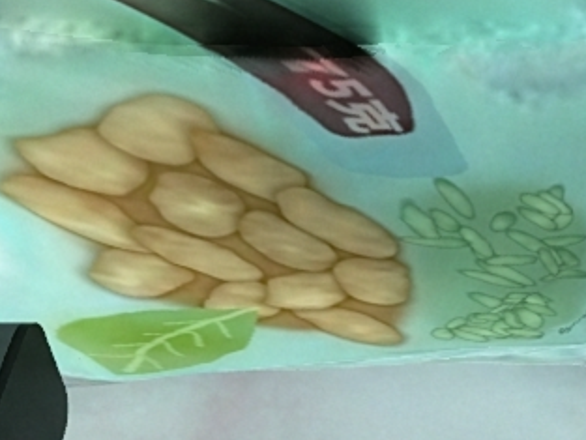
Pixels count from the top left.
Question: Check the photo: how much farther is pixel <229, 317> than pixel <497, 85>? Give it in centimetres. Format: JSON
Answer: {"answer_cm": 3.4}

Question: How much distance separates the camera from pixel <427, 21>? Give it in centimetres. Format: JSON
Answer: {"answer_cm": 17.5}

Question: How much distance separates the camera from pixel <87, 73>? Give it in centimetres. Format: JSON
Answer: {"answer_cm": 17.8}

